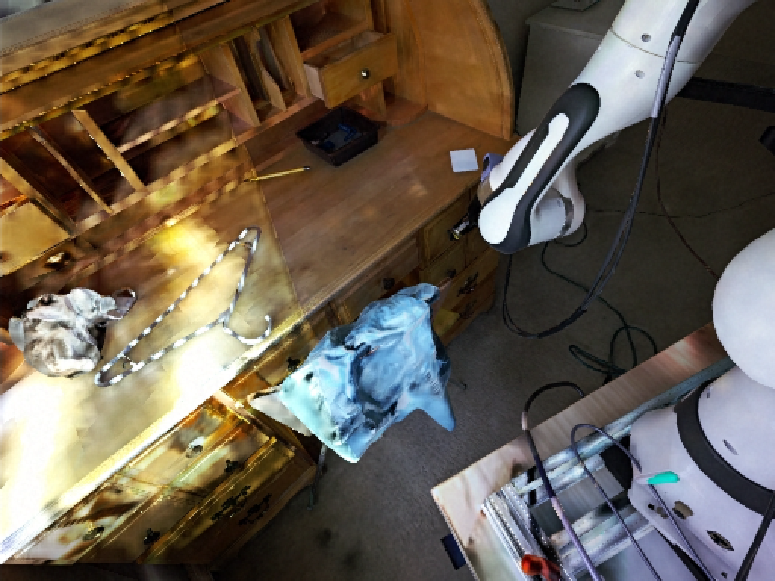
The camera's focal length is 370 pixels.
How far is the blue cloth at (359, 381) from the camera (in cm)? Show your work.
Actual span ≈ 28.6 cm
Opposite edges: (286, 405), (446, 353)
Span in pixels = √((446 − 286)² + (405 − 353)²) = 168 px
Distance = focal length × actual span / span in pixels = 370 × 28.6 / 168 = 63.0 cm
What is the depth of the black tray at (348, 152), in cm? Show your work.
Actual span ≈ 17.8 cm
Opposite edges: (311, 152), (369, 118)
Span in pixels = √((369 − 311)² + (152 − 118)²) = 67 px
Distance = focal length × actual span / span in pixels = 370 × 17.8 / 67 = 98.3 cm
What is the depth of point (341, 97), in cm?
83.7
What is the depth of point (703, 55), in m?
0.40
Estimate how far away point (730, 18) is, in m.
0.38
